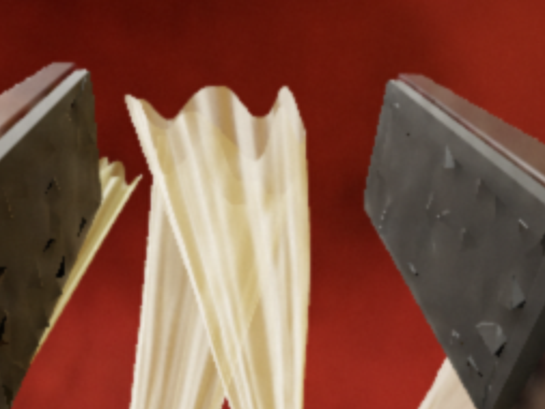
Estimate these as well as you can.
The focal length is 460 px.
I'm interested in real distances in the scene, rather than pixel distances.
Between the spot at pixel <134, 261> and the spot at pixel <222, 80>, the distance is 5.7 centimetres.
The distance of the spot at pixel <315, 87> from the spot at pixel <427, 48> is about 3.4 centimetres.
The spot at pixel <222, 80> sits 12.9 centimetres from the camera.
